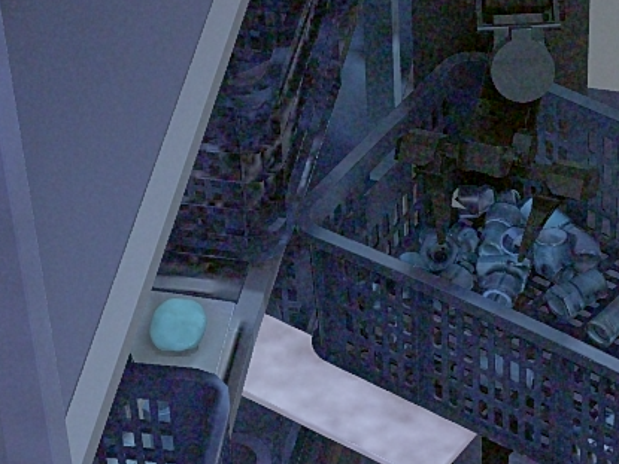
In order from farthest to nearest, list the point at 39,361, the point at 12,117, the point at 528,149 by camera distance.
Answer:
the point at 528,149, the point at 39,361, the point at 12,117

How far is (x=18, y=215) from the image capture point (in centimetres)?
174.8

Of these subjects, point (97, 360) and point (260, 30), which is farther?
point (260, 30)

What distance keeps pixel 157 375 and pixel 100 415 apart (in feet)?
0.973

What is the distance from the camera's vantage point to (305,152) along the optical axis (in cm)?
278.5

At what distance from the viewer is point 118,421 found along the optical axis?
2367mm

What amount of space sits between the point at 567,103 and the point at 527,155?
250 mm

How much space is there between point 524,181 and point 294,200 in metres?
0.256

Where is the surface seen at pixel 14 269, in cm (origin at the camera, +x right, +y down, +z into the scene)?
(-18.9, 2.4, 177.3)

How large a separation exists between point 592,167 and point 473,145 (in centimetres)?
13.2

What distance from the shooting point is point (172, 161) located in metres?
2.218

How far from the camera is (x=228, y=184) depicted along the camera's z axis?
8.754 feet

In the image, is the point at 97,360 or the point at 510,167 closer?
the point at 97,360

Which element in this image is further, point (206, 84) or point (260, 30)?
point (260, 30)

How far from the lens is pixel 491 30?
2548mm

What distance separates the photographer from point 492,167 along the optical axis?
8.315 feet

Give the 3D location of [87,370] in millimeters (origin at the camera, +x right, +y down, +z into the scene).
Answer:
(-164, 103, 2053)

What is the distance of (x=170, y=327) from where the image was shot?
2.628m

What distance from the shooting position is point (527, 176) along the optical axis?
2.602 m

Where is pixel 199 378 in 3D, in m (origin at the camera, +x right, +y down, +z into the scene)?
(-0.092, 0.122, 2.317)

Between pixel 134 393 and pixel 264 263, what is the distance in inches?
16.65

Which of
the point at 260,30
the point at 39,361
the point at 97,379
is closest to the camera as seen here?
the point at 39,361

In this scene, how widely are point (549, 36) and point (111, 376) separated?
936 mm
